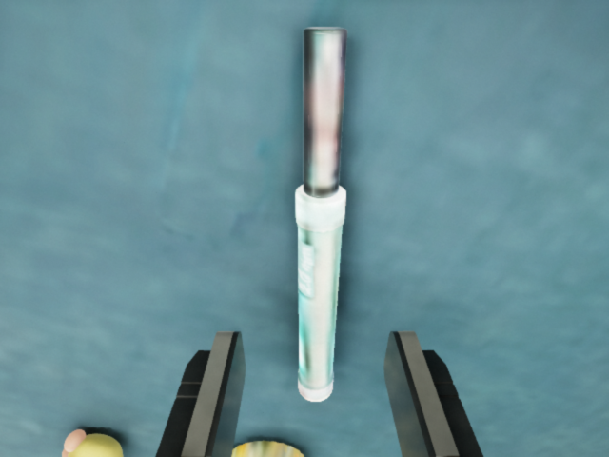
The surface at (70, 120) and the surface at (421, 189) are 4 in apart.
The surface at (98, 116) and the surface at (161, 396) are 6 in apart.
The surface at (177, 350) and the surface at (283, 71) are 5 in apart.
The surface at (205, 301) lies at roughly 6 in from the camera.
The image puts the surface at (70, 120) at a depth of 4 in.
